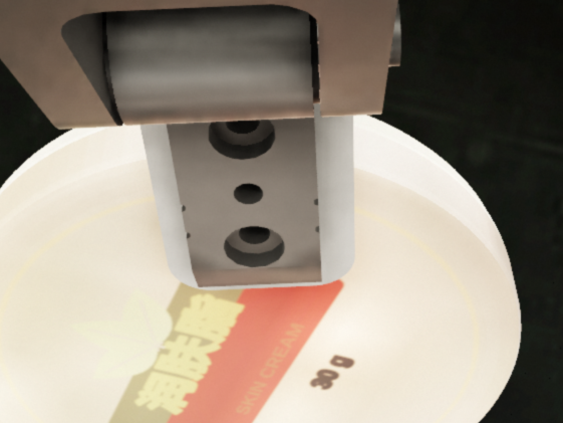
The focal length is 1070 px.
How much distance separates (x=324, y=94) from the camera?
0.244ft

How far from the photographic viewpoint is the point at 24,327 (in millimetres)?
145

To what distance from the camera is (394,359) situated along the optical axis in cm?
15.1

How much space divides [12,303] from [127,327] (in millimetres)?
15

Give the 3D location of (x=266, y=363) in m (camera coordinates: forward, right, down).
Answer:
(0.151, -0.002, 0.021)

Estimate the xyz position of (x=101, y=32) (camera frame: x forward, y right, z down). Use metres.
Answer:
(0.075, -0.013, -0.012)

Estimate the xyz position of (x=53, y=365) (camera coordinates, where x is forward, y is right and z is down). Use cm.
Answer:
(15.1, -3.2, 2.1)

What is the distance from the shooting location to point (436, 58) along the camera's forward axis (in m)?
0.315

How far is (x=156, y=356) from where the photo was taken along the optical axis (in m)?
0.150

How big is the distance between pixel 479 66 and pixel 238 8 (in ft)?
0.819

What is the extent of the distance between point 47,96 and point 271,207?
0.040 meters

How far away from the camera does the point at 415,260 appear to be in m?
0.137

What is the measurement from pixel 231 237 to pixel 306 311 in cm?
3.1

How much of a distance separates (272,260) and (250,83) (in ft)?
0.142

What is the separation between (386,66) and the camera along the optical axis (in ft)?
0.228

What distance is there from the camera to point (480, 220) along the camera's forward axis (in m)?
0.137

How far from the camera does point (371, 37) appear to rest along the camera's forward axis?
6.5 centimetres

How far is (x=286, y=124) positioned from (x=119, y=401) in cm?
7.0
